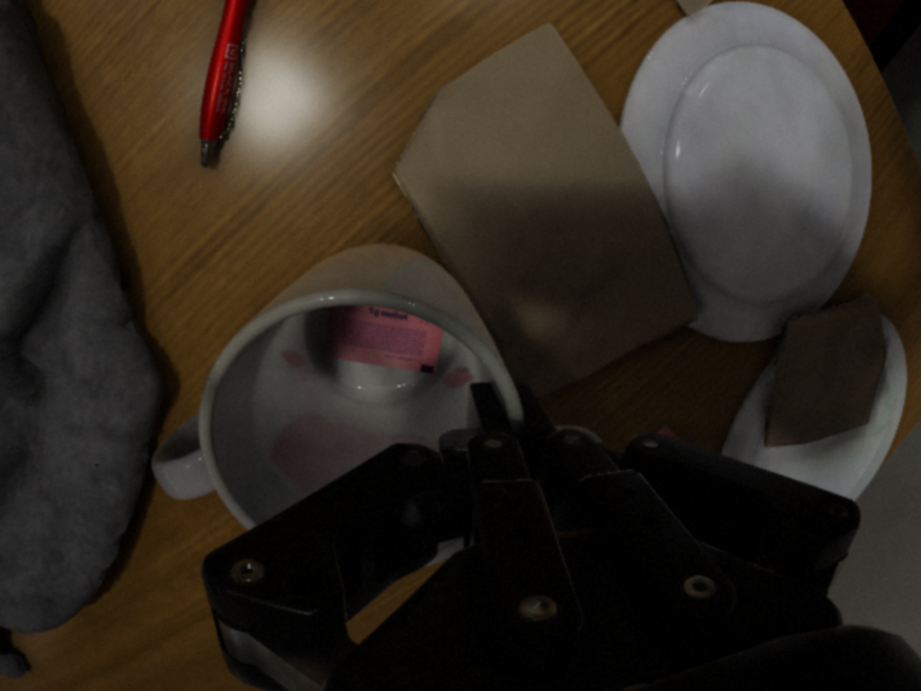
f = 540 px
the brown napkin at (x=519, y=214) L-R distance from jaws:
right by 1 inch
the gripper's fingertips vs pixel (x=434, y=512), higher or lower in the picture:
higher
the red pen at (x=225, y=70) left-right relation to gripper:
left
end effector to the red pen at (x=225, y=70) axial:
3 inches
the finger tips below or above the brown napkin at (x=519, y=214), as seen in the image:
below
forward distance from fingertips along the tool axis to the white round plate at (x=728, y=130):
3 inches
